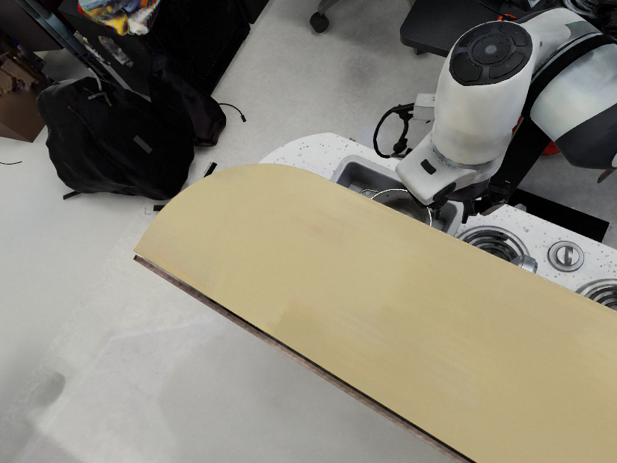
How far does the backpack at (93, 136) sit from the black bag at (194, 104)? 1.1 ft
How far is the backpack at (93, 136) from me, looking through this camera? 4.2 ft
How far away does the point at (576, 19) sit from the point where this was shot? 1.5 ft
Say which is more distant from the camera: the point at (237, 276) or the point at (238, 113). The point at (238, 113)
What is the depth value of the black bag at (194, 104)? 4.7 ft
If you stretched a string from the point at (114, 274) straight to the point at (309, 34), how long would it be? 3.7 ft
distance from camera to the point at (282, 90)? 5.3 ft
